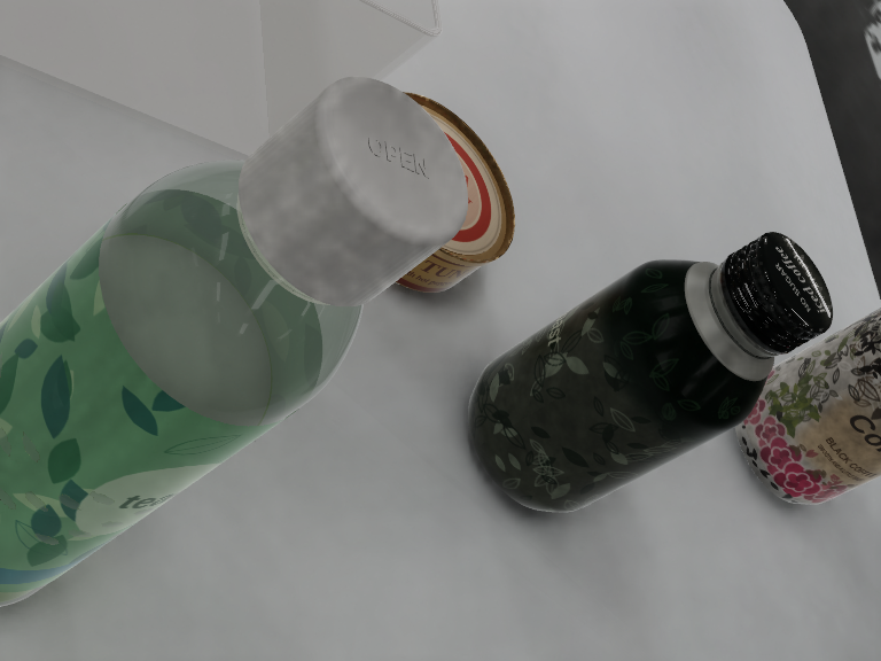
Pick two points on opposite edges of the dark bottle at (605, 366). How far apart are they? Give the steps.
Real span ≈ 6.3 cm
Edge pixels: (571, 309), (663, 464)
Span in the image = √((663 - 571)² + (464 - 309)²) = 180 px
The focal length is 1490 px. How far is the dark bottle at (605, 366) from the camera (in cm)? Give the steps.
Depth = focal length × real span / span in the image = 1490 × 6.3 / 180 = 52.1 cm
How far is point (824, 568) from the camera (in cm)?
68.3
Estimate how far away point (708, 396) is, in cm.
49.8
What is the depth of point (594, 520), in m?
0.584
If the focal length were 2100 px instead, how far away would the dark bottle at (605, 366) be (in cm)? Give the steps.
Depth = focal length × real span / span in the image = 2100 × 6.3 / 180 = 73.5 cm
